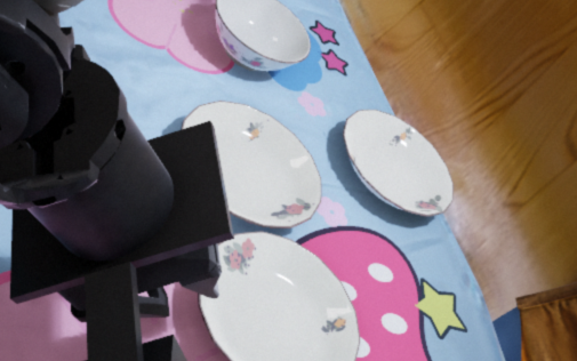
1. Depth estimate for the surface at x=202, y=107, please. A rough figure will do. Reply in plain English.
Close to 0.55 m.
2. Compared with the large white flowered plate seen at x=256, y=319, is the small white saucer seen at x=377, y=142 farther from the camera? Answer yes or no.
Yes
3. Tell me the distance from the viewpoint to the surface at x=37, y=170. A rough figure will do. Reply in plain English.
Roughly 0.28 m from the viewpoint.
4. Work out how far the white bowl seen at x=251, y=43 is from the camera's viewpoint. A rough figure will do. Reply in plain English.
Its depth is about 0.66 m.
